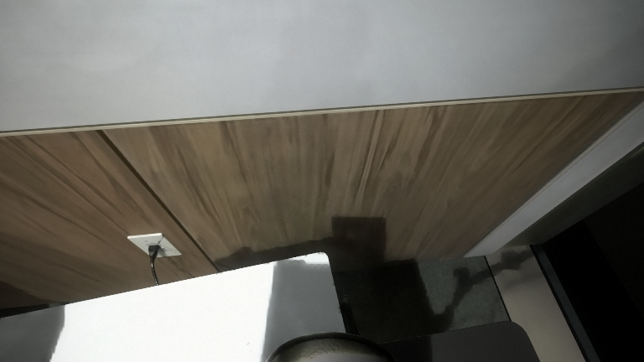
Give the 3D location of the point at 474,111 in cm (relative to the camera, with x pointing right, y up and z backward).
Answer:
(26.0, 12.0, -54.5)

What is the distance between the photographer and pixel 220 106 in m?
0.47

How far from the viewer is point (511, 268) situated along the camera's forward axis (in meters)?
1.27

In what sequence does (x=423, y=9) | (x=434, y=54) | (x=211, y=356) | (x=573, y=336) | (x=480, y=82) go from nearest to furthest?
(x=211, y=356) → (x=423, y=9) → (x=434, y=54) → (x=480, y=82) → (x=573, y=336)

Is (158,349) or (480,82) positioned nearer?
(158,349)

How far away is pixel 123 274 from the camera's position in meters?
1.01

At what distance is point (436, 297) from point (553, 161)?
69.8cm

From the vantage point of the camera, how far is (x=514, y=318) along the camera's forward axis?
1.17m

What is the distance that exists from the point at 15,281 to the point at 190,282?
1102 mm

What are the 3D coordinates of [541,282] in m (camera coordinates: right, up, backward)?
(0.858, -0.399, -1.246)

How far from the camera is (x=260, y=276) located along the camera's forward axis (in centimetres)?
24.9

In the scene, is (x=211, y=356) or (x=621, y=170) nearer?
(x=211, y=356)

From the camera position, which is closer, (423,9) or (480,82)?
(423,9)

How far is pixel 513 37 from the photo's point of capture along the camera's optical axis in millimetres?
427

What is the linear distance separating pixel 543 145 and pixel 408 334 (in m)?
0.80

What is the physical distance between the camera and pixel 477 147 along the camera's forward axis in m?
0.64

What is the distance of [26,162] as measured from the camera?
20.63 inches

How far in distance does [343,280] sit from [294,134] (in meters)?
0.85

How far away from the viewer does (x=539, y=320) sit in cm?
117.2

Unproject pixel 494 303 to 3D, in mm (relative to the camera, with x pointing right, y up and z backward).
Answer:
(651, -464, -1203)

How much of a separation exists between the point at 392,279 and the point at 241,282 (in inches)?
43.27

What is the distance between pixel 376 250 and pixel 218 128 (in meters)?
0.76

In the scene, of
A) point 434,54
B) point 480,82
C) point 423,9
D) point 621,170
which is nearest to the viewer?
point 423,9
